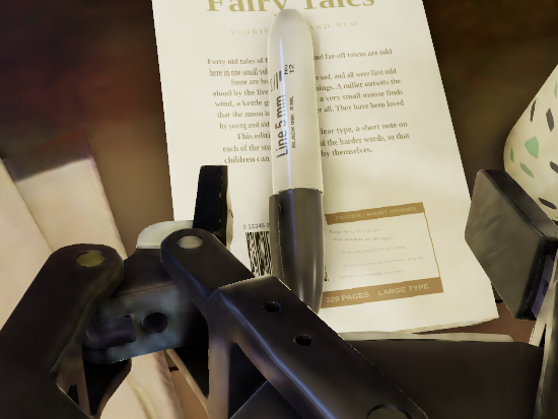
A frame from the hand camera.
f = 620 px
Question: How far away does pixel (214, 110) sit from the point where this was shot?
Answer: 10.5 inches.

Question: Distance of the grey marker at pixel (290, 63) from the lens?
Answer: 10.2 inches.

Question: I'm trying to figure out if pixel (512, 181) or pixel (70, 395) is closer to the camera. Which?
Answer: Pixel (70, 395).

Question: Please report the distance between the lens and pixel (411, 210).
Answer: 10.4 inches.

